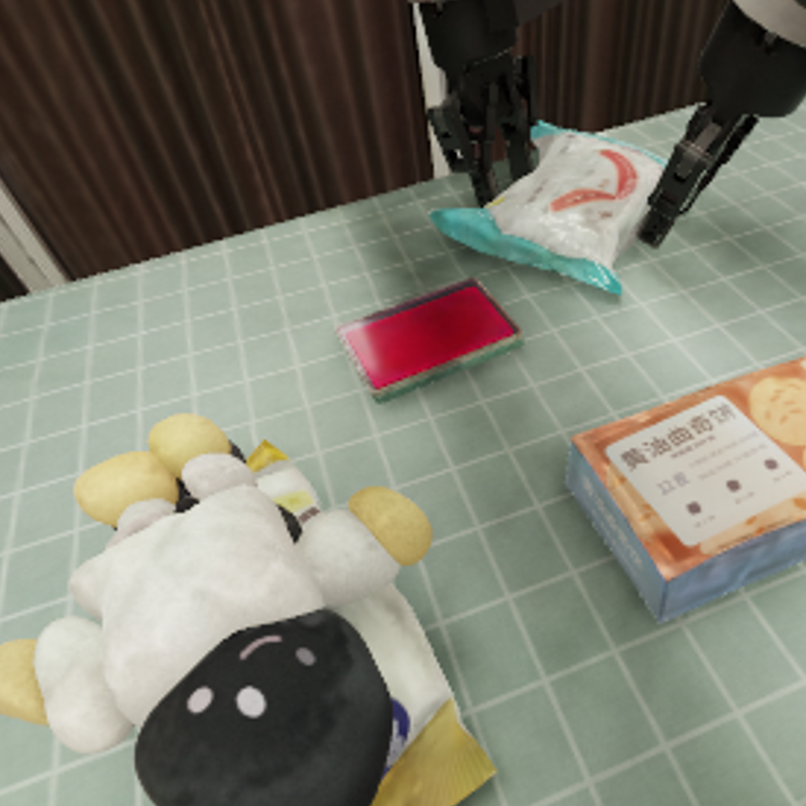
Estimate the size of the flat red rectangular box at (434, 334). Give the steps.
Actual size ≈ 12.1 cm
Opposite edges: (355, 366), (501, 307)
Size in pixels = √((501 - 355)² + (366 - 307)²) = 157 px
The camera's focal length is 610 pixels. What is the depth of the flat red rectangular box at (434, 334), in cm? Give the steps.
Distance from the camera = focal length · actual size / size in pixels = 610 · 12.1 / 157 = 47.0 cm
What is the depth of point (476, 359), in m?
0.44
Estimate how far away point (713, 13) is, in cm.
95.9
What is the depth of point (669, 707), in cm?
28.5
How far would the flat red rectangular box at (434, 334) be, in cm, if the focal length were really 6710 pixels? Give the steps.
Distance from the camera = focal length · actual size / size in pixels = 6710 · 12.1 / 157 = 517.1 cm
